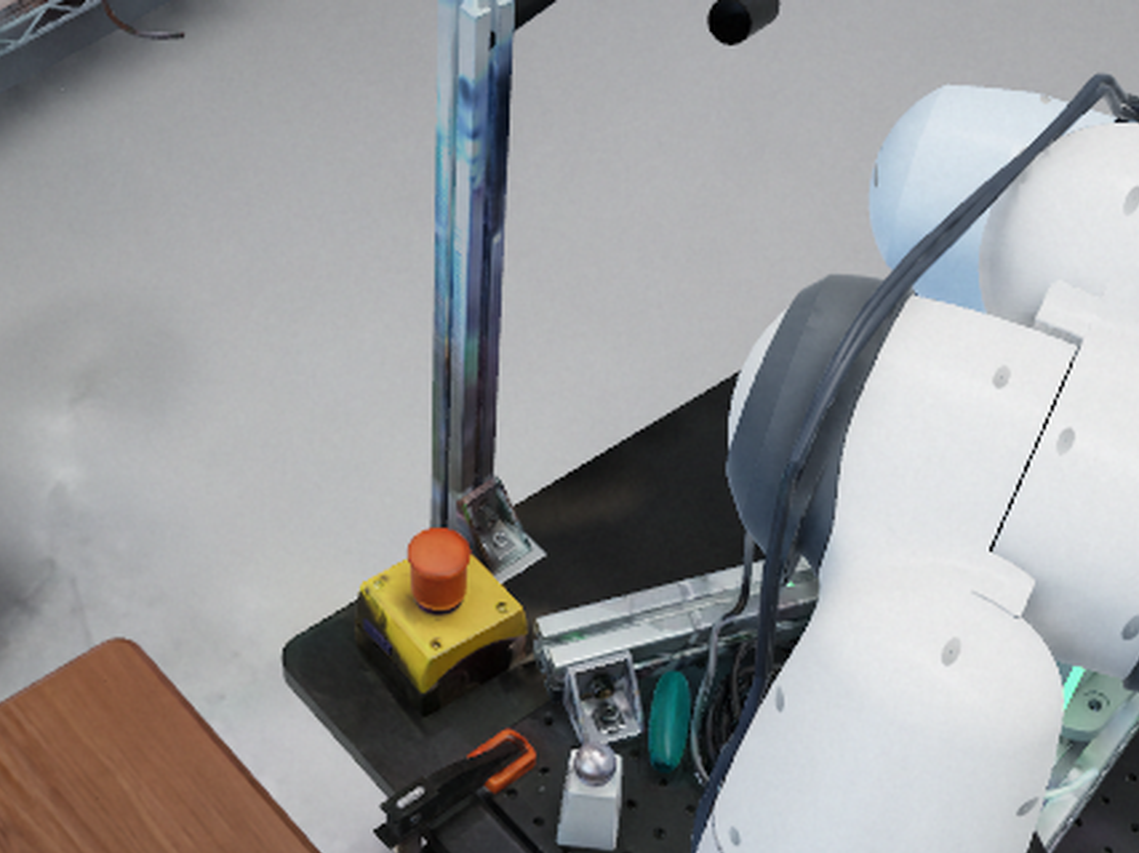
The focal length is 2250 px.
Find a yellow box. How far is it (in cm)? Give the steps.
Location: (430, 646)
Edges: (390, 568), (486, 681)
Apparent size = √((486 - 390)² + (681 - 568)²) = 148 px
Actual size ≈ 9.2 cm
Distance = focal length · actual size / apparent size = 2250 · 9.2 / 148 = 139.9 cm
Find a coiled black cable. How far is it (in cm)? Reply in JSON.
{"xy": [713, 747], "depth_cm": 134.1}
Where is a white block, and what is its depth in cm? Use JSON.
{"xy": [588, 798], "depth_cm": 127.7}
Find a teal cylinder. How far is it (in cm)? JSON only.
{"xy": [662, 731], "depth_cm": 134.3}
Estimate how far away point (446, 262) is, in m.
1.290
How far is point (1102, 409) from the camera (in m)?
0.779
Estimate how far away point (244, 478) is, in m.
2.385
